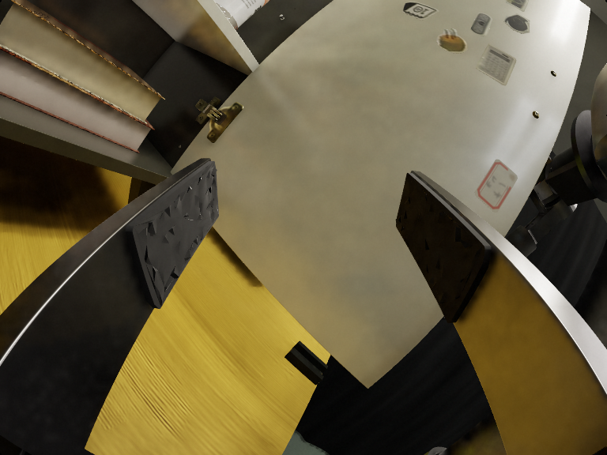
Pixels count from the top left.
Does the surface at <556, 185> appear deeper in the image than the surface at <99, 154>? (yes/no) Answer: yes
depth from camera for the cream book located at <105, 79>
No need to be exact. Write numbers in words. Answer: nineteen centimetres
which is deeper the surface at <245, 258> or the surface at <370, 377> Answer: the surface at <245, 258>
Estimate how far from the lens the surface at <361, 236> is. No need to be exact. Write numbers in words. Answer: twenty-four centimetres
How far is the surface at <558, 233> from the cream book located at <105, 79>? No need to be exact. Write numbers in words. Answer: one hundred sixty-one centimetres
which is deeper the surface at <558, 233> or the surface at <400, 252> Answer: the surface at <558, 233>
Work out how far the surface at <370, 377> is from the surface at <400, 252>. No need to be exact. Write numbers in words. Answer: twelve centimetres
I want to know how far the surface at <556, 185> is from the surface at <99, 154>. No need to be exact. Write numbers in words. Answer: seventy-four centimetres
